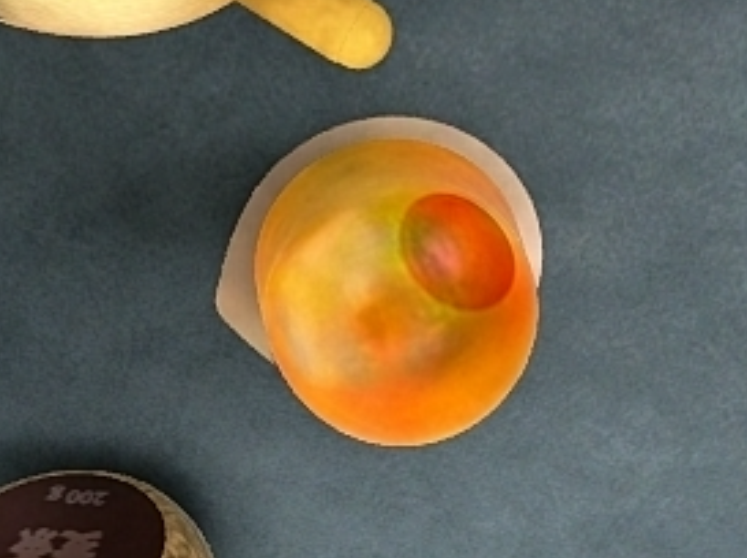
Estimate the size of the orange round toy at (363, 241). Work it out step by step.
Actual span ≈ 8.6 cm
Edges: (282, 160), (511, 389)
Span in pixels = √((511 − 282)² + (389 − 160)²) = 324 px
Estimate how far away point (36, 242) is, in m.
0.208
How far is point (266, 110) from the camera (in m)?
0.195
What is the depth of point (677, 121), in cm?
19.5
